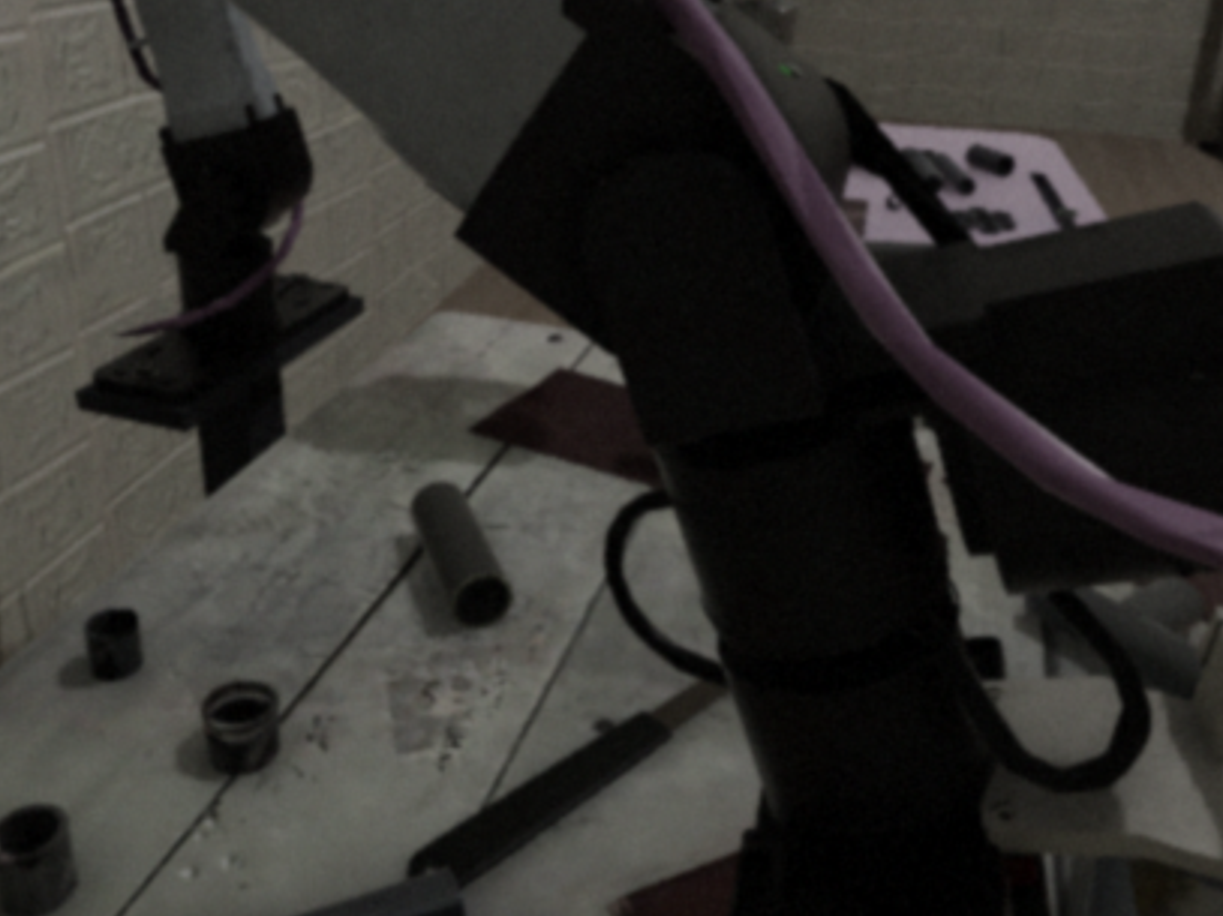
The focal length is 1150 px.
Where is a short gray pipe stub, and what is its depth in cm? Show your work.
Pixel: (46, 866)
Endpoints: (22, 808), (43, 915)
Span in pixels = √((43 - 22)² + (915 - 808)²) = 109 px
True span ≈ 3.4 cm
Distance = focal length × true span / span in pixels = 1150 × 3.4 / 109 = 35.9 cm
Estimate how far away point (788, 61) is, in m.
0.250
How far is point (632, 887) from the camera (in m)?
0.393
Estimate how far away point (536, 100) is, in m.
0.213
